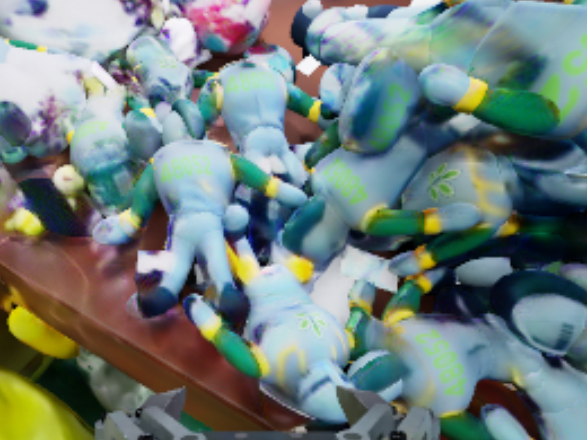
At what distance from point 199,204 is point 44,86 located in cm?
33.3

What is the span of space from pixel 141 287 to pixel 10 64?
1.485 ft

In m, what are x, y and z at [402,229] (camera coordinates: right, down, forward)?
(0.095, 0.013, 0.347)

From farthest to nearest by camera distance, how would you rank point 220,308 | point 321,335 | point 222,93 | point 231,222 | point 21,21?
point 21,21
point 222,93
point 231,222
point 220,308
point 321,335

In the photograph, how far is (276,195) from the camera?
38.8 cm

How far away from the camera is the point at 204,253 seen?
0.347m

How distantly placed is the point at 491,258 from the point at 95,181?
43.5cm

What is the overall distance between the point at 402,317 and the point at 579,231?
165 millimetres

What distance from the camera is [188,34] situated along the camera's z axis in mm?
633

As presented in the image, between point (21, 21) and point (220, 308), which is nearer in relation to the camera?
point (220, 308)

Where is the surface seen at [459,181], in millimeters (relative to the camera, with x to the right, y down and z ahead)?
(138, -28, 341)

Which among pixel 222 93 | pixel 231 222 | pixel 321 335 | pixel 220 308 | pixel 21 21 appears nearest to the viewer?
pixel 321 335

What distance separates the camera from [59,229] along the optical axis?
1.284ft

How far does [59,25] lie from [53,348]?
0.514 metres

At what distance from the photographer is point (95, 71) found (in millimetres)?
460

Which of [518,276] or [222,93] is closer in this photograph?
[518,276]

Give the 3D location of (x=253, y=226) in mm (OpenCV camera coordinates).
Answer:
(-51, 11, 405)

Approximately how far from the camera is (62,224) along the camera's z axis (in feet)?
1.291

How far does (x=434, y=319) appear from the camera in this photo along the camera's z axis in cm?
34.8

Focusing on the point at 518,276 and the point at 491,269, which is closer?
the point at 518,276

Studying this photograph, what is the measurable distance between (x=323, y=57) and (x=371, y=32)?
5.5 centimetres

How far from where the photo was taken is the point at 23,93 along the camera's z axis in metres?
0.466

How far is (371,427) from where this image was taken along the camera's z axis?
0.379 feet
